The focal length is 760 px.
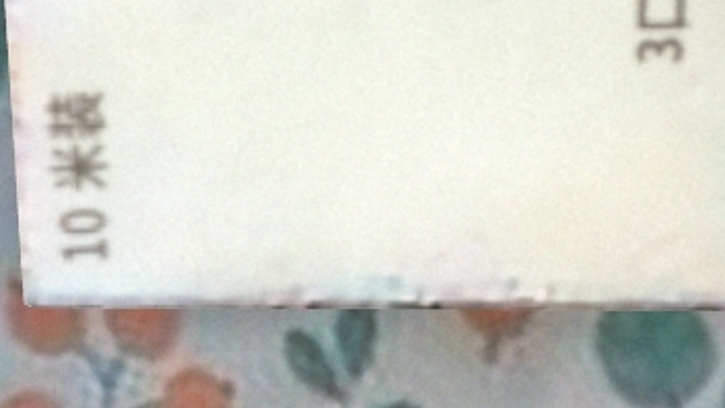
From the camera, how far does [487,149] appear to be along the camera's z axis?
15.2cm

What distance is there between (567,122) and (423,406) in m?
0.096

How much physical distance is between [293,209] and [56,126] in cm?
5.0

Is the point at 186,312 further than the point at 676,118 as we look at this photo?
Yes

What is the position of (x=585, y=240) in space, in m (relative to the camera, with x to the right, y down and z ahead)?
(0.046, 0.007, 0.152)

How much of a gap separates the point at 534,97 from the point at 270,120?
0.174 feet

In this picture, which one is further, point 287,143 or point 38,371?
point 38,371

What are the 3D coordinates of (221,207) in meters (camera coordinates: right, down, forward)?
(-0.029, 0.001, 0.157)

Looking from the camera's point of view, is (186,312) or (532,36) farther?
(186,312)

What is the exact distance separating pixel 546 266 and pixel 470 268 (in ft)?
0.051

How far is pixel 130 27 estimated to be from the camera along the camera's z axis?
0.509 feet

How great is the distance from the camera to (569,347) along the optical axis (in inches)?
7.99

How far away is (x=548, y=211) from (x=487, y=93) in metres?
0.027

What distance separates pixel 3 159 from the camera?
0.210m

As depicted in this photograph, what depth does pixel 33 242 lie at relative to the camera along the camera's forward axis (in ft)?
0.529

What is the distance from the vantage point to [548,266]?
153 millimetres

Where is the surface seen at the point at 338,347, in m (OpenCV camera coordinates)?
(-0.006, 0.039, 0.208)

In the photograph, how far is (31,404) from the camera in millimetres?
217

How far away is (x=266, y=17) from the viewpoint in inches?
6.02

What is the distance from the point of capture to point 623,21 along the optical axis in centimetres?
14.7

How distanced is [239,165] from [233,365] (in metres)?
0.076
